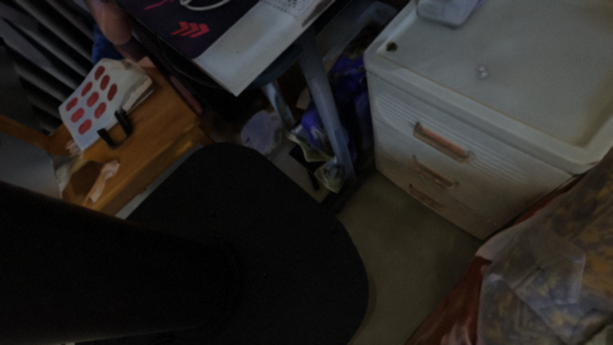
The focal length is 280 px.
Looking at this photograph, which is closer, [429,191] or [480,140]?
[480,140]

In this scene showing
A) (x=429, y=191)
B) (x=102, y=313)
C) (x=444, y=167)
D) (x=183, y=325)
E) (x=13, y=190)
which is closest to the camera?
(x=13, y=190)

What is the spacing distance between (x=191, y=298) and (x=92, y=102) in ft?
2.546

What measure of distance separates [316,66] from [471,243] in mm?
717

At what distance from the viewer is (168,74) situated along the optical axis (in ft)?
3.738

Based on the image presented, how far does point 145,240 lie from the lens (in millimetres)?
395

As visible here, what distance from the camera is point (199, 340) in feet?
1.813

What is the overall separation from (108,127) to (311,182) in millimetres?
671

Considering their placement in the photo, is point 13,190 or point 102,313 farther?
point 102,313

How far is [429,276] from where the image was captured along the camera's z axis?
0.846m

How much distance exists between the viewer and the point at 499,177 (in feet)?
1.682

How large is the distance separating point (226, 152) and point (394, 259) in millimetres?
602

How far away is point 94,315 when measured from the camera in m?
0.319

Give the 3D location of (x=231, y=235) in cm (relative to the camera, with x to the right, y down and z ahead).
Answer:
(-16.6, 14.0, 62.6)

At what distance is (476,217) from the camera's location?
27.68 inches

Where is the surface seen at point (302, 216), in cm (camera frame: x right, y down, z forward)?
(-0.8, 9.3, 59.9)

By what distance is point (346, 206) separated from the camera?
100.2 cm
